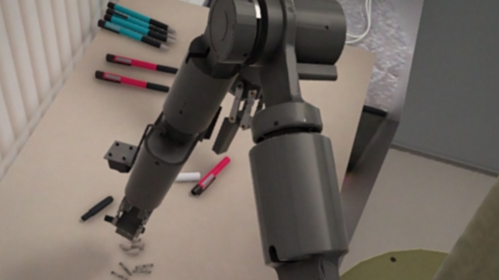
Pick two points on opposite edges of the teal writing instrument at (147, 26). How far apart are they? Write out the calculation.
Physical size ≈ 12.9 cm
Opposite edges: (106, 10), (176, 37)
Apparent size = √((176 - 106)² + (37 - 10)²) = 75 px
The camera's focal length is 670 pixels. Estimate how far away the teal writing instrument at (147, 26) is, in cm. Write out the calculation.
Depth = focal length × physical size / apparent size = 670 × 12.9 / 75 = 115.2 cm
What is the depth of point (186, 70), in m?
0.560
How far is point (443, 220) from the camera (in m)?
1.932
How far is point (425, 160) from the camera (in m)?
2.062
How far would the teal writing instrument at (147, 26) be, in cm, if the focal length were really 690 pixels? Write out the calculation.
Depth = focal length × physical size / apparent size = 690 × 12.9 / 75 = 118.7 cm
